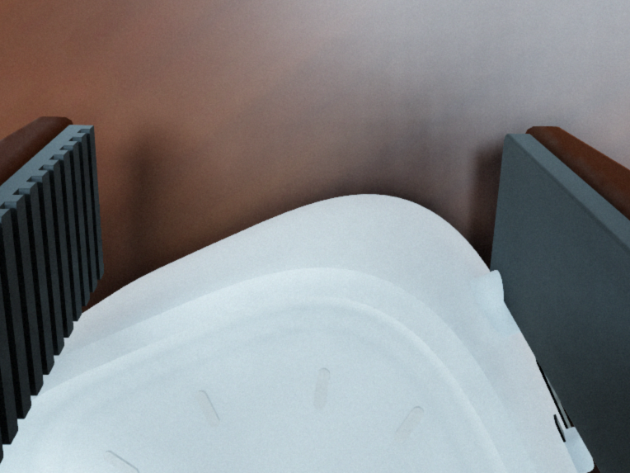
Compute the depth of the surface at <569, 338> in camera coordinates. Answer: Approximately 8.2 centimetres.
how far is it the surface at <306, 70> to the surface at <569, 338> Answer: Looks like 6.9 centimetres.
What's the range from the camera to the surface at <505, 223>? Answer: 10.6 centimetres from the camera.
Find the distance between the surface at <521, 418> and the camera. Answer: 9.9 centimetres or so.
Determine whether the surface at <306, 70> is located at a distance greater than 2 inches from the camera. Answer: Yes
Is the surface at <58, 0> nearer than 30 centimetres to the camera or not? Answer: Yes
